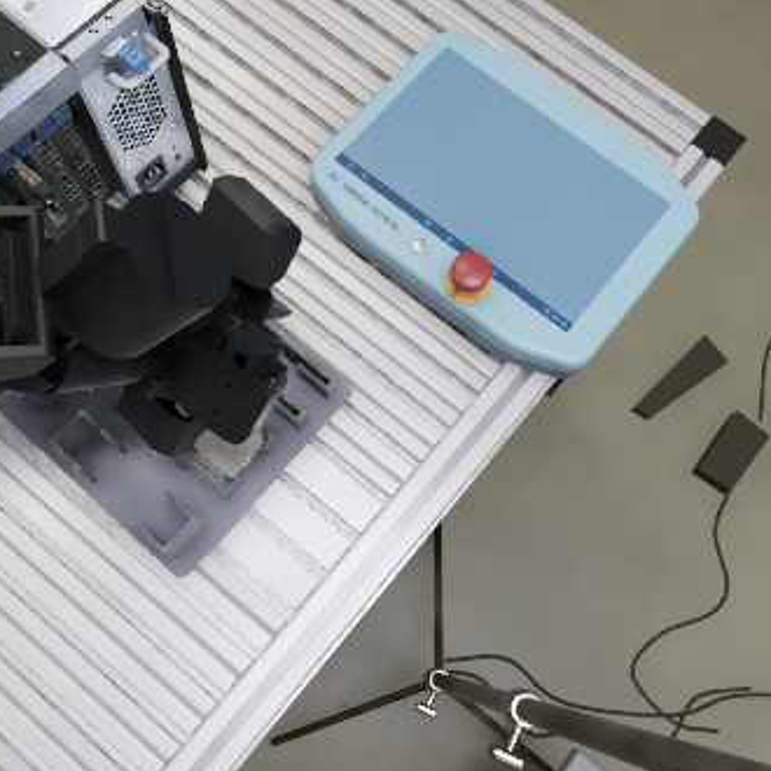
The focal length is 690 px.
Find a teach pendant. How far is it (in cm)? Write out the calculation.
Position in the image: (491, 248)
Opposite edges: (370, 100), (635, 301)
Apparent size = √((635 − 370)² + (301 − 100)²) = 333 px
Physical size ≈ 29.1 cm
Depth = focal length × physical size / apparent size = 690 × 29.1 / 333 = 60.3 cm
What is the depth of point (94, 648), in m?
0.526
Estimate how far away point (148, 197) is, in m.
0.305
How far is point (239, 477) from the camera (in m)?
0.556
